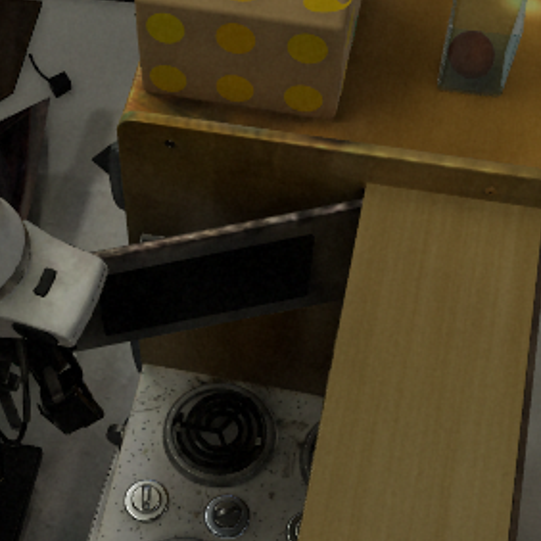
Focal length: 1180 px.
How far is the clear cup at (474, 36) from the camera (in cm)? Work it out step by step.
Physical size ≈ 6.0 cm
Edge pixels: (447, 31), (517, 45)
Apparent size = √((517 - 447)² + (45 - 31)²) = 71 px
Distance from the camera = focal length · physical size / apparent size = 1180 · 6.0 / 71 = 99.7 cm
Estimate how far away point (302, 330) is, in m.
1.302
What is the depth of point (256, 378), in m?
1.427
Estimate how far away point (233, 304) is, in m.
1.163
